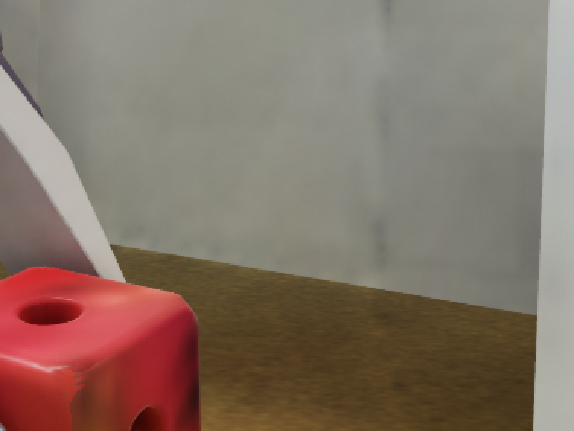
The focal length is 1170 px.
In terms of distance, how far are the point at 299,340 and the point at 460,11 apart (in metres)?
0.184

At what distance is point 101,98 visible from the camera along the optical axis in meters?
0.696

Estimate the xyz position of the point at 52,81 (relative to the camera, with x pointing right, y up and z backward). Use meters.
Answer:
(-0.147, 0.084, -0.719)

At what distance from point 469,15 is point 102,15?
0.791ft

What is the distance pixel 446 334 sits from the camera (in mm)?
501

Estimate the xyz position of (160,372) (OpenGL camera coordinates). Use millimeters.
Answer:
(-20, -24, -183)

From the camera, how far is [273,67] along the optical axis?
62.1cm

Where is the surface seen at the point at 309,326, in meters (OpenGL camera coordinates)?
(0.009, -0.047, -0.503)

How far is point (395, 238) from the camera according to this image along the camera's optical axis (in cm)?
58.7

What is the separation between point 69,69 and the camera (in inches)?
27.95

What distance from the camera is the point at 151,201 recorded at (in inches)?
26.74

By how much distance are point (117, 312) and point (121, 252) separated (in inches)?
19.48

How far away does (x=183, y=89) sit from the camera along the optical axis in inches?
25.91

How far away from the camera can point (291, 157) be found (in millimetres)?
619

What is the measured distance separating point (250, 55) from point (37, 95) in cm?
17.1

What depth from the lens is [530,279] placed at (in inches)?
21.57
